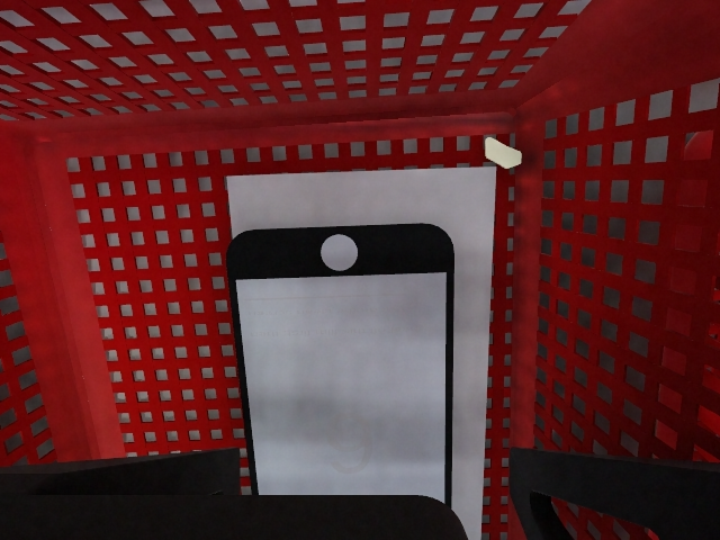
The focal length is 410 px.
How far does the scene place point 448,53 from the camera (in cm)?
8.8

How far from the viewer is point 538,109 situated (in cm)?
11.4

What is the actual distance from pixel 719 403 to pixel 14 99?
0.16 metres

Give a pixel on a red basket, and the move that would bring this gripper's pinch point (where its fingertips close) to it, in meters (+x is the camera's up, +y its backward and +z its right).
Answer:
[666, 57], offset (0.098, 0.049, 0.051)

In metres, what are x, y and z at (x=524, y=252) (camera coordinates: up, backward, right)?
(0.005, -0.129, 0.052)

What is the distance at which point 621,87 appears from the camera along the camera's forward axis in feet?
0.28

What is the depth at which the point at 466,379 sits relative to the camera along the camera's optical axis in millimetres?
138

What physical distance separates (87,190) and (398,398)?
4.78 inches

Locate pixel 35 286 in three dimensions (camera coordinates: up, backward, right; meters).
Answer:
(-0.005, -0.131, -0.103)

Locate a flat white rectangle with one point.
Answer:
(449, 196)

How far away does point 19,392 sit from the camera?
0.12 metres

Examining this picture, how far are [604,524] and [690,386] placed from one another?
1.98 inches

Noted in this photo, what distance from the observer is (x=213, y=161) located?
0.13 m

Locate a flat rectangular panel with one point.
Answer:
(307, 322)

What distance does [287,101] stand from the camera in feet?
0.36

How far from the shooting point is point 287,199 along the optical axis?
4.96 inches

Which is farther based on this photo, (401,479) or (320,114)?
(401,479)

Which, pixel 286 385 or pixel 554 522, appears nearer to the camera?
pixel 554 522

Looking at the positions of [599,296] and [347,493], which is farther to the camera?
[347,493]

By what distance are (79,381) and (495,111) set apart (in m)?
0.17
